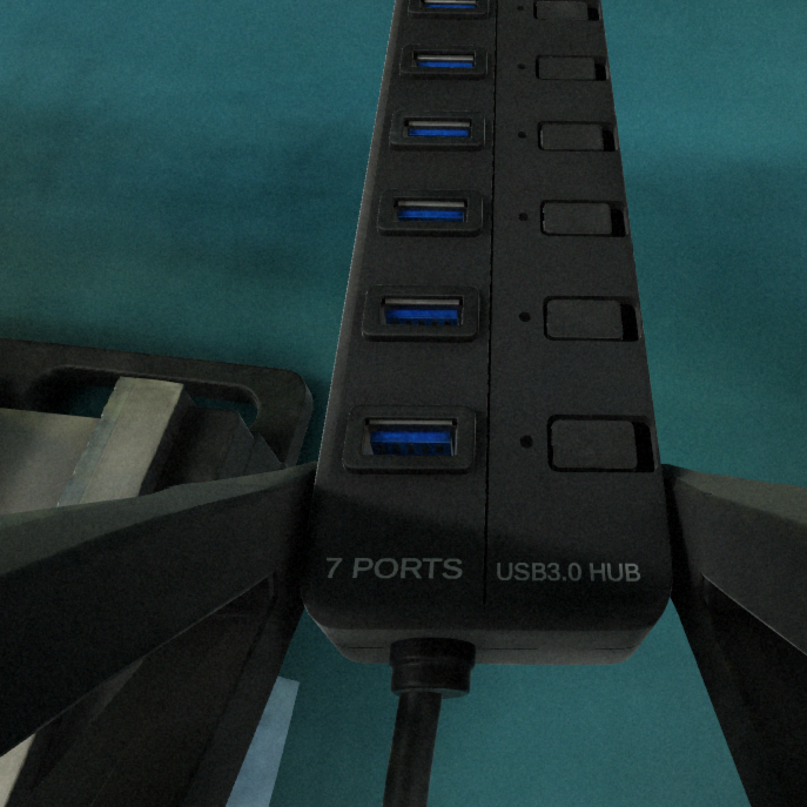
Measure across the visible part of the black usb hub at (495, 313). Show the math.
Physical span ≈ 4.6 cm
Edge pixels: (343, 312), (641, 315)
Span in the image = √((641 − 343)² + (315 − 312)²) = 298 px
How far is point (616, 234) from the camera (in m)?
0.124
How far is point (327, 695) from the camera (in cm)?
18.9
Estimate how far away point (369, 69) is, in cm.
33.2
